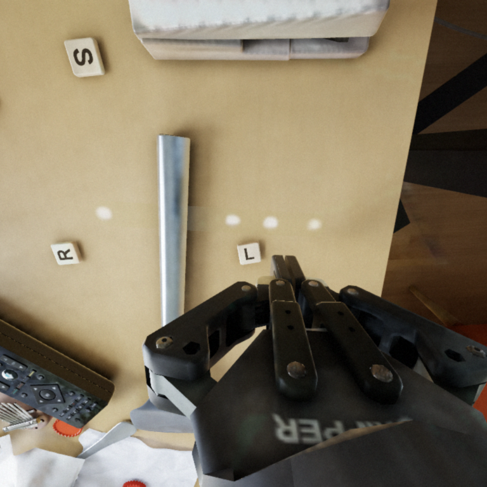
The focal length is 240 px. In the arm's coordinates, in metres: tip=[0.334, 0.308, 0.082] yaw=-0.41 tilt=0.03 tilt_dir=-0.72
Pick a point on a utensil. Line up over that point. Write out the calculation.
Utensil: pixel (114, 434)
Where the gripper would land: (273, 245)
Offset right in the image: about -0.171 m
Offset up in the image: about -0.250 m
Image right, in the arm's axes = (cos(yaw), sin(yaw)) = (cos(-0.41), sin(-0.41)) = (0.917, -0.399)
Image up, in the arm's axes = (-sin(yaw), cos(yaw)) = (0.399, 0.917)
Move = offset right * image right + offset up * image up = -0.171 * (0.917, -0.399) + (-0.250) * (0.399, 0.917) = (-0.257, -0.161) m
Goal = tip + move = (0.334, 0.308) + (-0.257, -0.161) = (0.077, 0.147) m
Length of the move = sqrt((-0.257)^2 + (-0.161)^2) = 0.303 m
Lined up before the move (within 0.02 m)? 0.303 >= 0.02, so no
